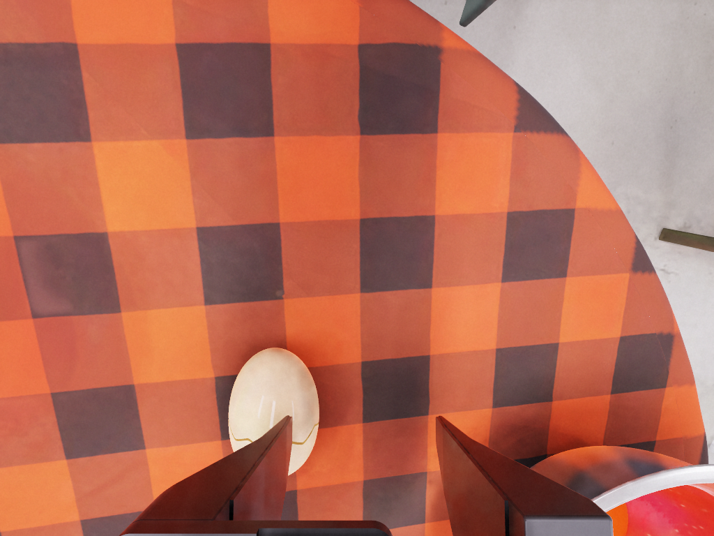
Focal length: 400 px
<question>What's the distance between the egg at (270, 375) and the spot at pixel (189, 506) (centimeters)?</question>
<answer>Around 8.6 centimeters</answer>
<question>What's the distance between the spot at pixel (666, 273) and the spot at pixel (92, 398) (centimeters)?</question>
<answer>Around 135.1 centimeters</answer>
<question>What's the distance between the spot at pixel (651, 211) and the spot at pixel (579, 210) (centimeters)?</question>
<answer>Around 107.1 centimeters</answer>
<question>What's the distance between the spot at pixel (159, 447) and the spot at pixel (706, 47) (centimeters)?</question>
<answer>Around 137.6 centimeters</answer>
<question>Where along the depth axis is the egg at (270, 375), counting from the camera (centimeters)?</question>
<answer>Around 18.0 centimeters</answer>
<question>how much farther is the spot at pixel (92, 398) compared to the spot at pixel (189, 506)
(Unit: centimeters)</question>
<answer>Around 11.3 centimeters</answer>
